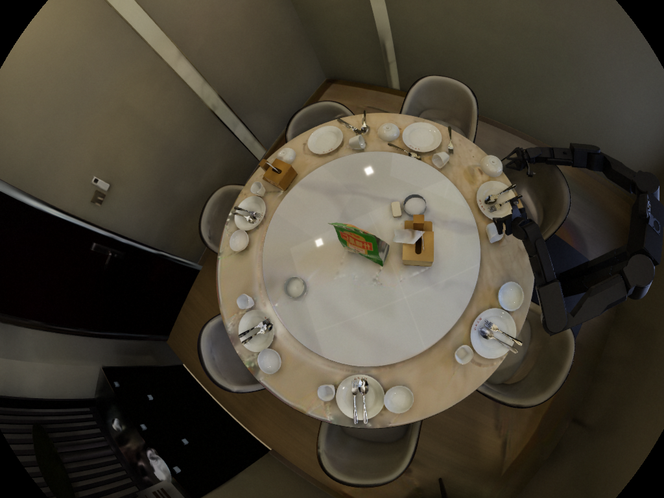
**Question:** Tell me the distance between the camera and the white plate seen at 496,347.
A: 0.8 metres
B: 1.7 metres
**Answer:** A

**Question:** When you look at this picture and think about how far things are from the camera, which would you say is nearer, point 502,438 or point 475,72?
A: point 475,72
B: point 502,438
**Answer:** B

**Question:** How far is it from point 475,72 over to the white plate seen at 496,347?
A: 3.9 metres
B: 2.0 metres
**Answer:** B

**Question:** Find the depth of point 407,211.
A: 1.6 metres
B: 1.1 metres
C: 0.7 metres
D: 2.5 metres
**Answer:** B

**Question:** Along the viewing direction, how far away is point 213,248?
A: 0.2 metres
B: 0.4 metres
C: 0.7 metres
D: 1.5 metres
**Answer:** D

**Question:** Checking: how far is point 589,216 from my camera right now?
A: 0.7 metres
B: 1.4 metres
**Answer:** B

